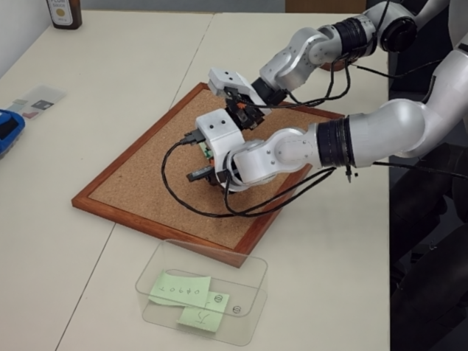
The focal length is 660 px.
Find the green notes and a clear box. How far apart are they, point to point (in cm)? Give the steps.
Green notes: pixel (208, 304), depth ≈ 85.5 cm
Clear box: pixel (243, 309), depth ≈ 84.5 cm
Offset in the image plane ≈ 4.4 cm
Depth offset = 85.5 - 84.5 = 1.0 cm
Distance = sqrt(offset in the image plane^2 + depth offset^2) = sqrt(4.4^2 + 1.0^2) = 4.5 cm
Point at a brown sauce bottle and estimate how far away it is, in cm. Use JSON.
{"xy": [67, 17], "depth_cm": 157.5}
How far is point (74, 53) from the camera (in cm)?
149.4
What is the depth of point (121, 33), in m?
1.559
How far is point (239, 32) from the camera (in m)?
1.512
